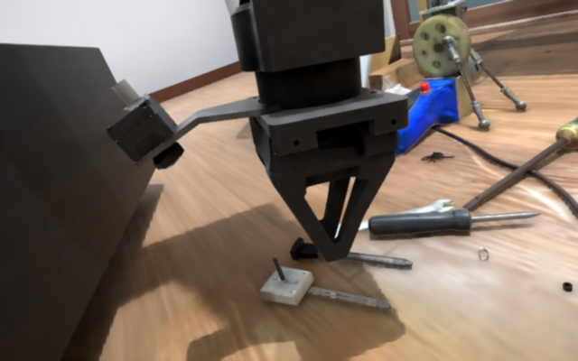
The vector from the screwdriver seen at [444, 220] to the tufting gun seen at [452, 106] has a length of 10 inches.
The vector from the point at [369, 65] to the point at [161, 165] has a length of 27 inches.
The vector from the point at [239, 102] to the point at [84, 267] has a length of 8 inches.
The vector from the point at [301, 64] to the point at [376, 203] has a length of 9 inches.
